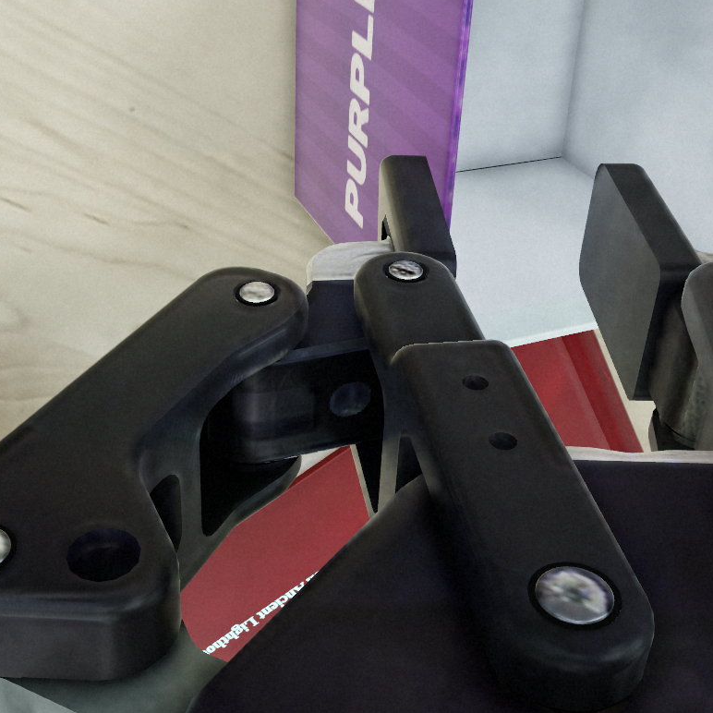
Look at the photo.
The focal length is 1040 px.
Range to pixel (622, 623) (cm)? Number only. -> 7.6
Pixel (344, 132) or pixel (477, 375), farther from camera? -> pixel (344, 132)
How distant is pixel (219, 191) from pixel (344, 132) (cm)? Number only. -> 4.6
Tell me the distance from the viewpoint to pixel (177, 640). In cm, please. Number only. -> 8.9
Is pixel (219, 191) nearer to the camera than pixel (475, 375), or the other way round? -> pixel (475, 375)
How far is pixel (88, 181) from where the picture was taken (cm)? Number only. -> 24.5
